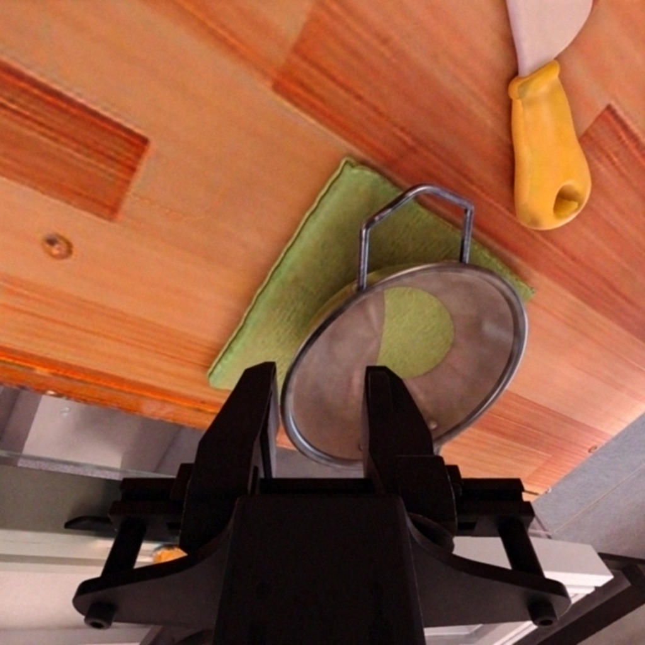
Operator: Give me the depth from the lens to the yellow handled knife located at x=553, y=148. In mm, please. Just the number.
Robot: 143
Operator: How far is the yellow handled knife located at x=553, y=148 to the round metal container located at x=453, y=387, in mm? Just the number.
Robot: 101
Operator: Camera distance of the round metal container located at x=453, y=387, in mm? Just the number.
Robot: 195
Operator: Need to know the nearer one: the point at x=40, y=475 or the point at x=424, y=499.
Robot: point at x=424, y=499
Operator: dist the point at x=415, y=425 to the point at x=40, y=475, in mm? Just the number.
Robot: 244
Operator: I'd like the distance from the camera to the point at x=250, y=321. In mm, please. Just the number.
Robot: 167
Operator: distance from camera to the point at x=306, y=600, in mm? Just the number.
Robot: 60
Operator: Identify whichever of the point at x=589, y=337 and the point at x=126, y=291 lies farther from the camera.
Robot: point at x=589, y=337
